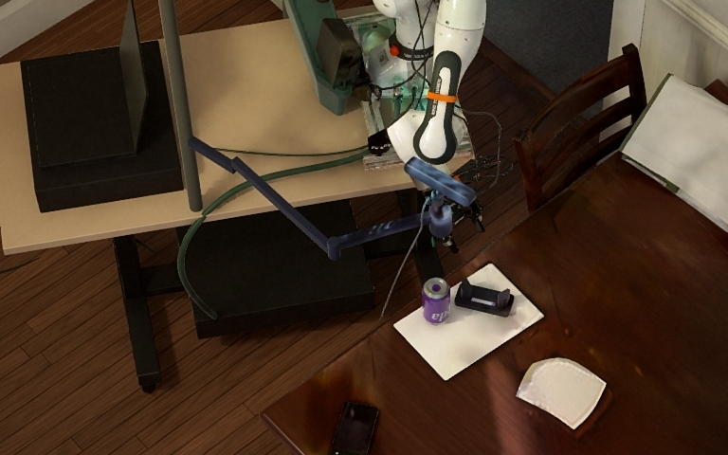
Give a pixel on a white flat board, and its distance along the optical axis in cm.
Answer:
(434,346), 448.3 cm

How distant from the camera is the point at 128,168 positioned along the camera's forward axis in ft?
15.375

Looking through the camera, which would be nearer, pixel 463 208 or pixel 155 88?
pixel 463 208

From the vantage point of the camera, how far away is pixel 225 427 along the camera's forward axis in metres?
5.258

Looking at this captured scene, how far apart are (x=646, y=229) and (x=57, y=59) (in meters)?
1.566

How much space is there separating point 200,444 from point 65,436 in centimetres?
37.5

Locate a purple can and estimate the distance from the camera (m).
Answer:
(440, 300), 4.425 m

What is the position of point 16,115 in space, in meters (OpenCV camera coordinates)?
(-0.896, -0.290, 4.913)

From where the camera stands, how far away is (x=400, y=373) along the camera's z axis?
14.603 ft

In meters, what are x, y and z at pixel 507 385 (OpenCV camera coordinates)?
(0.334, 0.367, 4.422)

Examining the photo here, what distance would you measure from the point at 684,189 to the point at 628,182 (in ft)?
0.511

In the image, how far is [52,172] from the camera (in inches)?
184.32

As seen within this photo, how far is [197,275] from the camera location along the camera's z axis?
5.284 meters

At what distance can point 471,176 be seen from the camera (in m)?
4.399

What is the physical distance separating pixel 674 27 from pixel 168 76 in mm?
1334

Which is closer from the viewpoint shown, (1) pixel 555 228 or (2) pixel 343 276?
(1) pixel 555 228

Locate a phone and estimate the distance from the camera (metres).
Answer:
(353, 432), 4.343 metres

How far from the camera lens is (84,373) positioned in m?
5.376

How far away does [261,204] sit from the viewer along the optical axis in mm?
4725

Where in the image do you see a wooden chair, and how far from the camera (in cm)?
(536,176), 469.3 cm
